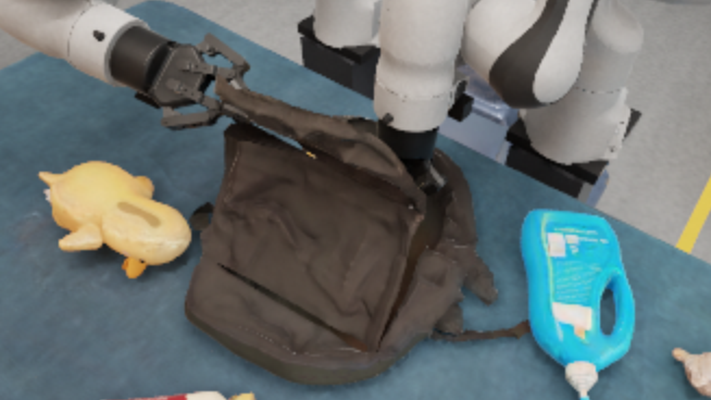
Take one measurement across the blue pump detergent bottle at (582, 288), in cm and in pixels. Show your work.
Real size ≈ 13.6 cm
Opposite edges: (528, 294), (628, 283)
Size in the image = √((628 - 528)² + (294 - 283)²) = 101 px
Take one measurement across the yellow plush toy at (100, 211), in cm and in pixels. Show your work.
Real size ≈ 20.2 cm
Opposite edges: (46, 189), (186, 247)
Size in the image = √((186 - 46)² + (247 - 189)²) = 152 px
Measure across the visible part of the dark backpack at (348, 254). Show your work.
Real size ≈ 45.9 cm
Opposite edges: (194, 210), (497, 298)
Size in the image = √((497 - 194)² + (298 - 210)²) = 316 px
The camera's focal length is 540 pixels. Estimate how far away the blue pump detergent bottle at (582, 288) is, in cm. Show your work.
Distance from the camera = focal length × real size / size in the image = 540 × 13.6 / 101 = 72.7 cm
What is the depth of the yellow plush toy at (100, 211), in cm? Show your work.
Distance from the camera = focal length × real size / size in the image = 540 × 20.2 / 152 = 71.8 cm
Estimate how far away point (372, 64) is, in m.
1.143
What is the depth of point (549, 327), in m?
0.668
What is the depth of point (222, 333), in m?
0.650
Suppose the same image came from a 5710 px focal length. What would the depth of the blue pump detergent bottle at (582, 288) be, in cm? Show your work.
Distance from the camera = focal length × real size / size in the image = 5710 × 13.6 / 101 = 768.9 cm
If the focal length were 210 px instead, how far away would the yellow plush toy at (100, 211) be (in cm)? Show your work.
Distance from the camera = focal length × real size / size in the image = 210 × 20.2 / 152 = 27.9 cm
